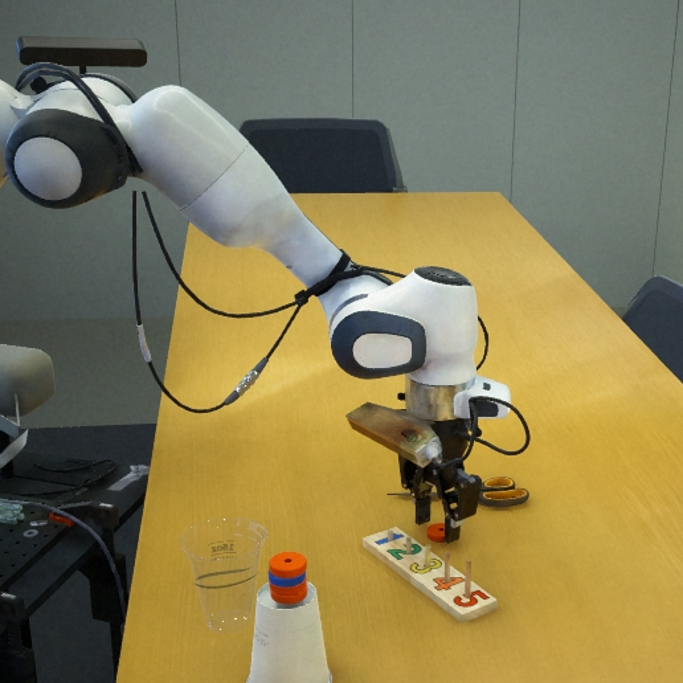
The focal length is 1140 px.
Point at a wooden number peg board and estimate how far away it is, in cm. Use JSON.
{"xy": [459, 587], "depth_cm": 136.5}
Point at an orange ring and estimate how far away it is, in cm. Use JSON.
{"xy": [283, 569], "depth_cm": 112.8}
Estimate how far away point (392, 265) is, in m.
2.692
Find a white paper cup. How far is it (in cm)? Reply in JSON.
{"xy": [295, 638], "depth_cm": 114.4}
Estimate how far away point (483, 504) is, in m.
1.582
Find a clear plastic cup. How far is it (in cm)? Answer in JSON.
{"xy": [237, 540], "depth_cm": 130.5}
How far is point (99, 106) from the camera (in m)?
1.187
